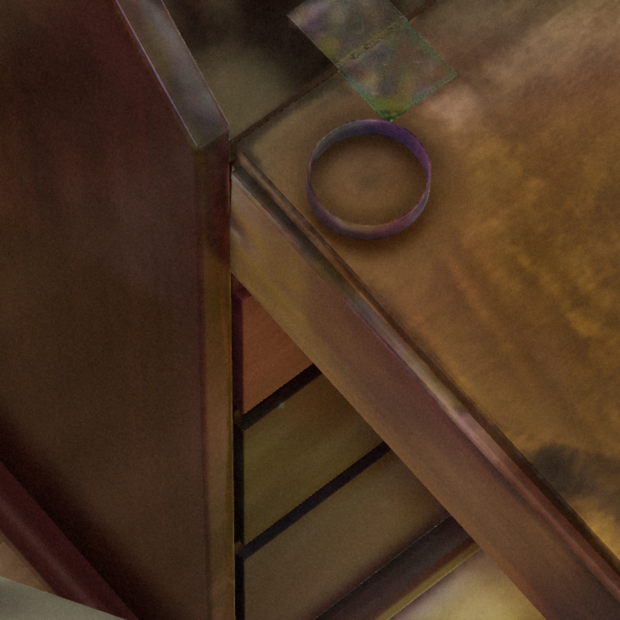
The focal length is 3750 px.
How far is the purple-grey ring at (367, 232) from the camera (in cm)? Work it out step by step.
Actual size: about 5.7 cm
Edges: (368, 118), (368, 240)
Size in pixels = 240 - 118 = 122 px
Depth = focal length * actual size / size in pixels = 3750 * 5.7 / 122 = 175.2 cm
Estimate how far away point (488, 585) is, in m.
2.469
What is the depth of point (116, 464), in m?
2.085
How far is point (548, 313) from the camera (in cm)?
165.3
